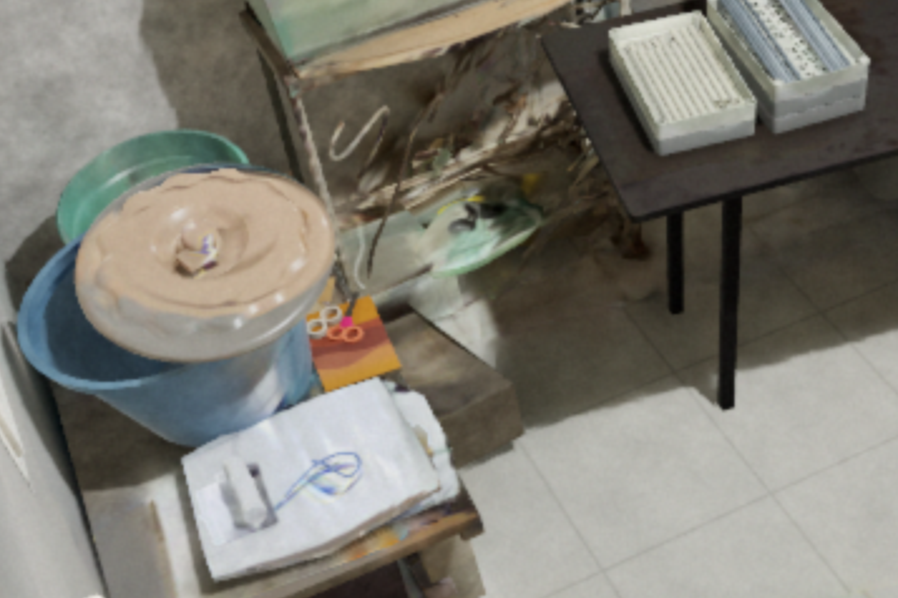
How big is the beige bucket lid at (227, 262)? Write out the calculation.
Actual size ≈ 42.1 cm
Endpoints: (75, 262), (334, 262)
Size in the image = 334 - 75 = 259 px
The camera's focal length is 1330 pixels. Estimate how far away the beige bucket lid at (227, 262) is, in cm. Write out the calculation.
Distance from the camera = focal length * actual size / size in the image = 1330 * 42.1 / 259 = 216.2 cm
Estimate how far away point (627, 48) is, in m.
2.52
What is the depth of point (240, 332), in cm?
208.2
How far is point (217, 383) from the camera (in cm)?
221.2
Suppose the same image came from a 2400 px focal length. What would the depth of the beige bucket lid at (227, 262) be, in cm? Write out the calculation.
Distance from the camera = focal length * actual size / size in the image = 2400 * 42.1 / 259 = 390.1 cm
